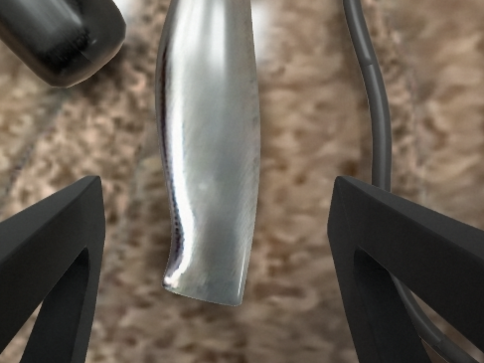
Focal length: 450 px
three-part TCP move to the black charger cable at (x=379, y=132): 4.4 centimetres right, then 0.1 centimetres up, then 2.9 centimetres forward
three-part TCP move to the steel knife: 0.2 centimetres right, then 2.0 centimetres up, then 3.8 centimetres forward
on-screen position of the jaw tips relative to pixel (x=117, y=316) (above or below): above
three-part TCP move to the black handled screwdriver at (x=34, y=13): 4.0 centimetres left, then 3.3 centimetres up, then 2.5 centimetres forward
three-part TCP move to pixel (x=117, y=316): 2.6 centimetres left, then 5.2 centimetres down, then 1.5 centimetres forward
